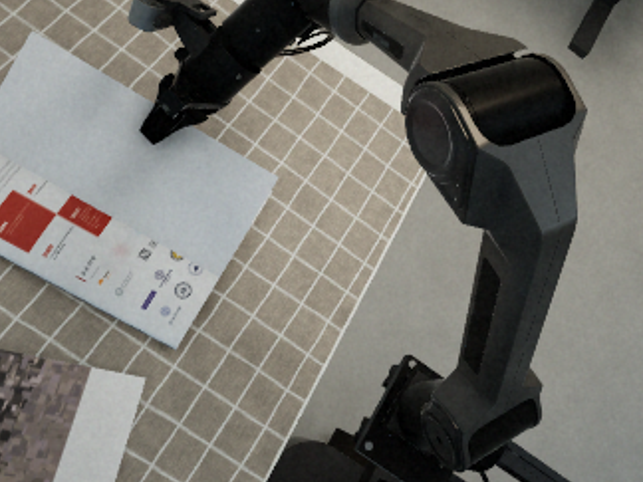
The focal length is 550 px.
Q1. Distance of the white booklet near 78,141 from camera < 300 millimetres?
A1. Nope.

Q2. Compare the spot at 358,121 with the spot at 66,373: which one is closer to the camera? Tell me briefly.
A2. The spot at 66,373 is closer.

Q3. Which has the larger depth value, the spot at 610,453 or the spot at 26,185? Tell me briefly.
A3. I'd go with the spot at 610,453.

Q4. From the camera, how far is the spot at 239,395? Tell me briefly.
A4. I'd say 607 millimetres.

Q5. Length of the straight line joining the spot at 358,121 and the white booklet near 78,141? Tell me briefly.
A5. Best guess: 340 millimetres.

